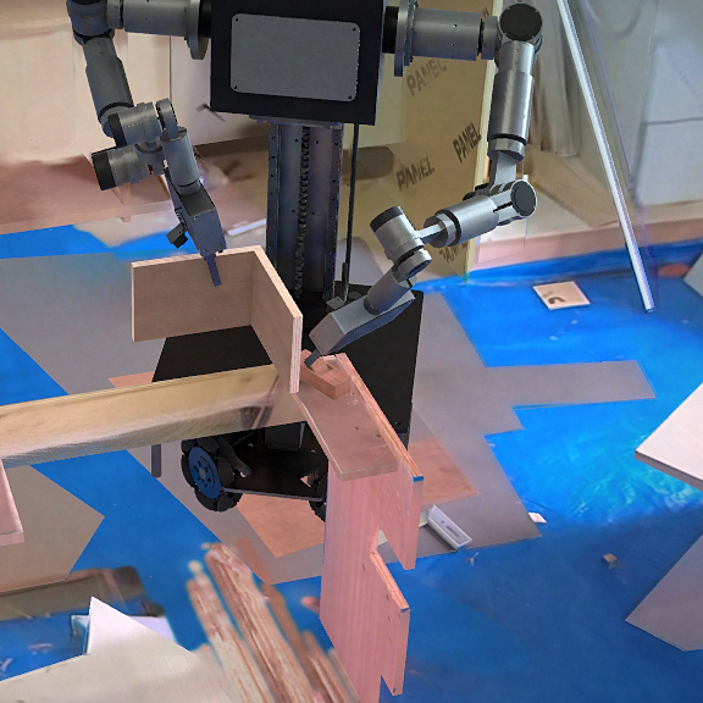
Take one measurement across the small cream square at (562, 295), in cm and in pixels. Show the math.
Physical size ≈ 11.7 cm
Edge pixels: (538, 297), (584, 294)
Size in pixels = √((584 − 538)² + (297 − 294)²) = 46 px
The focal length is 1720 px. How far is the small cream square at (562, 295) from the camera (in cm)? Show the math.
Distance from the camera = focal length × physical size ÷ size in pixels = 1720 × 11.7 ÷ 46 = 437.5 cm
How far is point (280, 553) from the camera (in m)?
3.410
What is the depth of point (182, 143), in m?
2.607
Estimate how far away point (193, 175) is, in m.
2.646
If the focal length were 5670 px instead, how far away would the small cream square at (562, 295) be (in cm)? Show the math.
Distance from the camera = focal length × physical size ÷ size in pixels = 5670 × 11.7 ÷ 46 = 1442.2 cm
